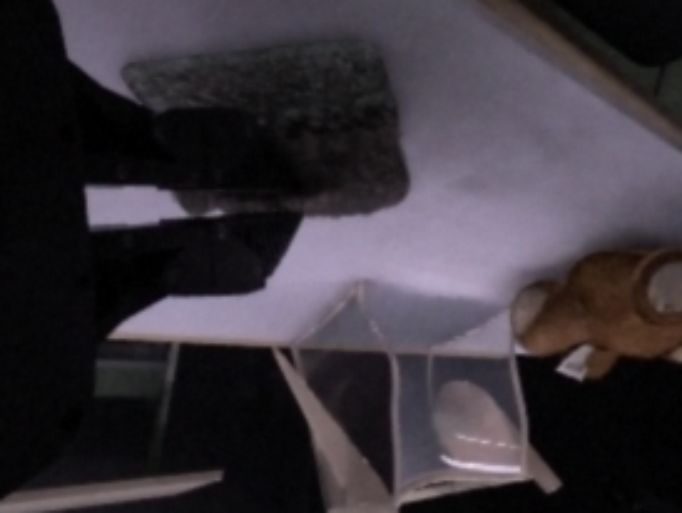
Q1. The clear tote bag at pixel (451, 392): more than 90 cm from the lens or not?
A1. no

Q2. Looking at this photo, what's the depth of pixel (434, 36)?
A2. roughly 19.9 cm

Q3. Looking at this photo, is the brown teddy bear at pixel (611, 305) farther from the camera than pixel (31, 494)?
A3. no

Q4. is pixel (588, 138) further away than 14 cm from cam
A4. yes

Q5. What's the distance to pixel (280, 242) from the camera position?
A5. roughly 19.3 cm

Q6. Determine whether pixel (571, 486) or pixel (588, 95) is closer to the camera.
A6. pixel (588, 95)

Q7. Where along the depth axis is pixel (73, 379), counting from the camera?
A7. roughly 8.2 cm

